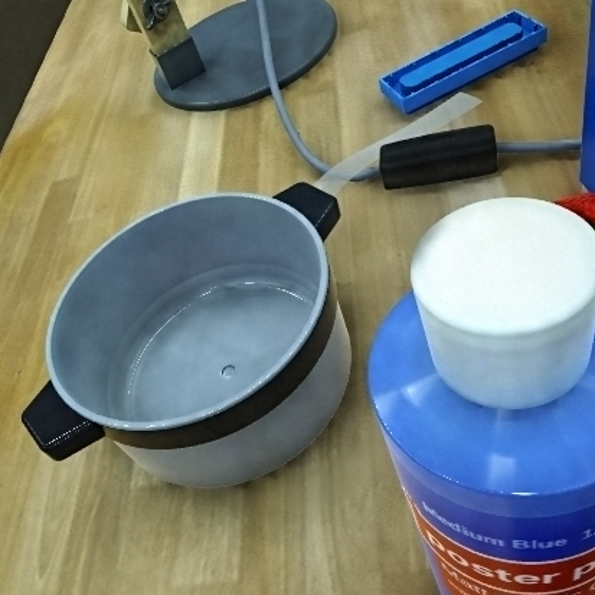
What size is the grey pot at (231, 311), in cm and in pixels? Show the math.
Actual size: about 12.6 cm
Endpoints: (46, 350), (345, 328)
Apparent size = sqrt((345 - 46)^2 + (350 - 328)^2) = 300 px
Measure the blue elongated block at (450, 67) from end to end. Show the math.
Actual size: about 9.9 cm
Endpoints: (389, 99), (539, 23)
Apparent size = sqrt((539 - 389)^2 + (99 - 23)^2) = 168 px
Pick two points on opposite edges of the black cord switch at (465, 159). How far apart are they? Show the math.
Actual size: about 2.7 cm
Endpoints: (460, 128), (468, 178)
Apparent size = sqrt((468 - 460)^2 + (178 - 128)^2) = 51 px
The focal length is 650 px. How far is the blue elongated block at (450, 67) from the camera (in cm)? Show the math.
Depth = focal length * actual size / apparent size = 650 * 9.9 / 168 = 38.3 cm
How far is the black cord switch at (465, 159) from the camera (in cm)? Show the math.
Depth = focal length * actual size / apparent size = 650 * 2.7 / 51 = 34.4 cm
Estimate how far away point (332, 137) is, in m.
0.403
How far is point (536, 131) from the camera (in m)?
0.349
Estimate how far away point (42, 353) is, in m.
0.363
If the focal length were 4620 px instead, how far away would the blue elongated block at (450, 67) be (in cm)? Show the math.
Depth = focal length * actual size / apparent size = 4620 * 9.9 / 168 = 272.2 cm
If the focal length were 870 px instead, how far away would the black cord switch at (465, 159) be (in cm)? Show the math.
Depth = focal length * actual size / apparent size = 870 * 2.7 / 51 = 46.1 cm
